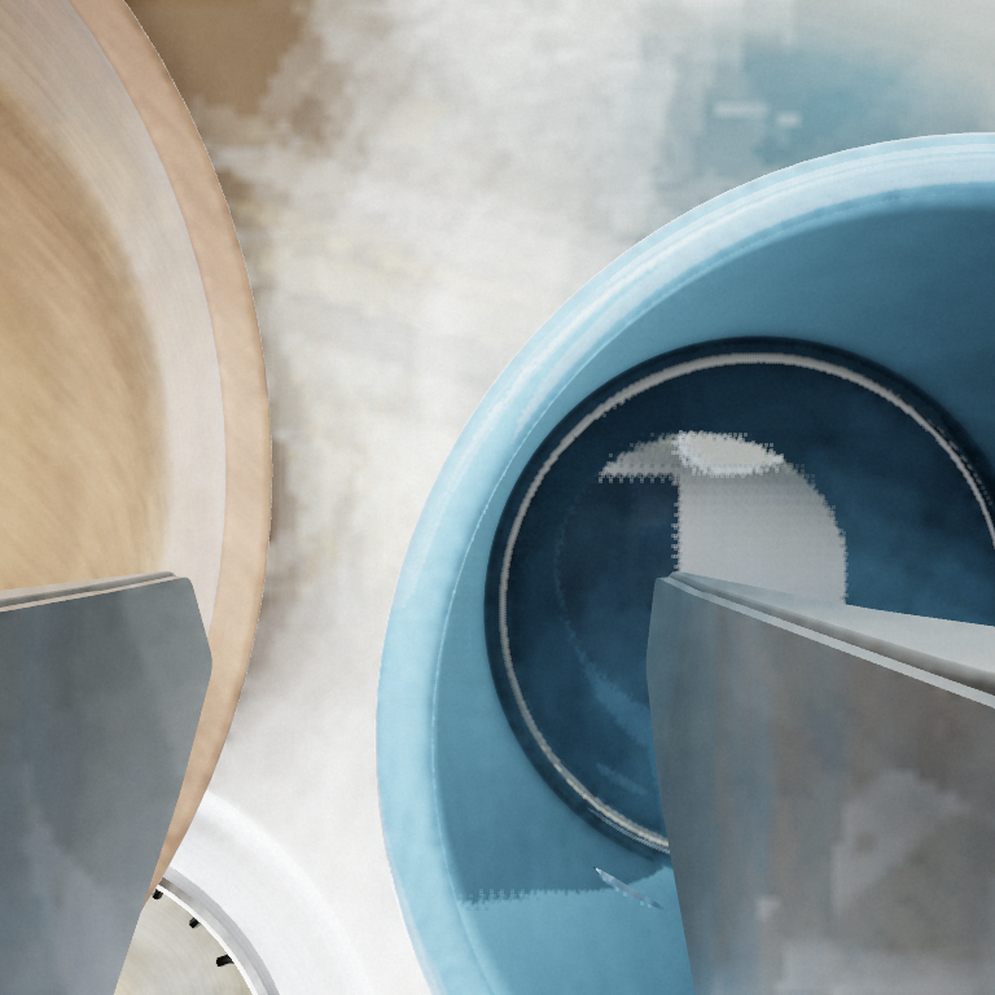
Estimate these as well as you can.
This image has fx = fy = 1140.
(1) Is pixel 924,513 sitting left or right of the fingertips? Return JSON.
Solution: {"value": "right"}
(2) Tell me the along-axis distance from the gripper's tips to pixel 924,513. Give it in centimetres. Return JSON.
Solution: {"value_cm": 5.3}
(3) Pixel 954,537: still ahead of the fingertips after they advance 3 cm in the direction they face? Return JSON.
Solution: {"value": true}
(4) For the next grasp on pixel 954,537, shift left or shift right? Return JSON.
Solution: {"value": "right"}
